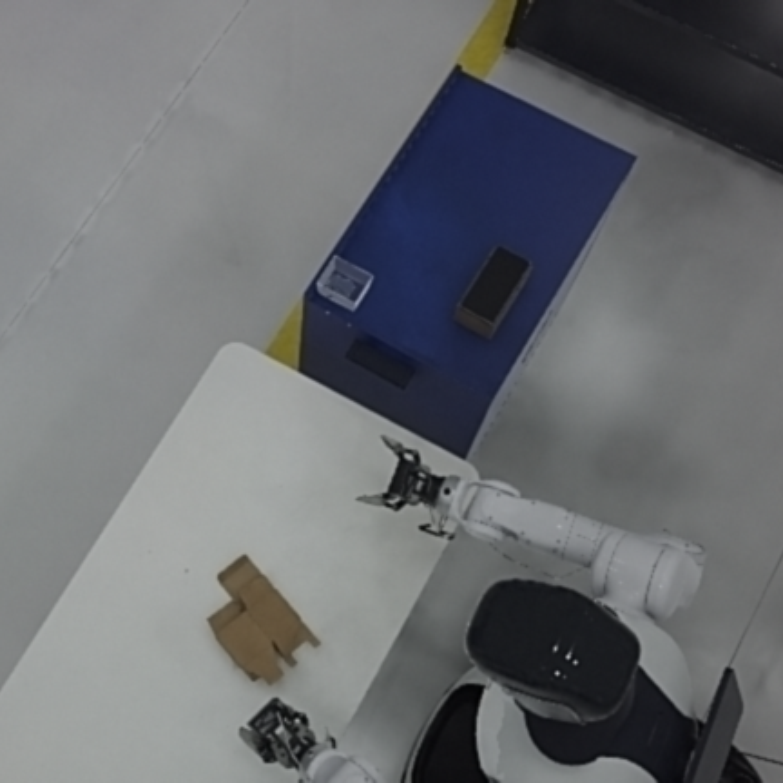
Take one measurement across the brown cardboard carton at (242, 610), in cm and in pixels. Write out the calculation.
Physical span ≈ 21.6 cm
Endpoints: (217, 580), (290, 666)
Span in pixels = √((290 − 217)² + (666 − 580)²) = 113 px
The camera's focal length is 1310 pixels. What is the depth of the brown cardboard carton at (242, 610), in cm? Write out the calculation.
Distance from the camera = focal length × physical span / span in pixels = 1310 × 21.6 / 113 = 250.4 cm
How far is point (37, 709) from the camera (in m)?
2.47
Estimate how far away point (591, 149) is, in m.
2.70
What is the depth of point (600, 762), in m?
1.76
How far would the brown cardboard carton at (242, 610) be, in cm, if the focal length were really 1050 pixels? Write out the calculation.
Distance from the camera = focal length × physical span / span in pixels = 1050 × 21.6 / 113 = 200.7 cm
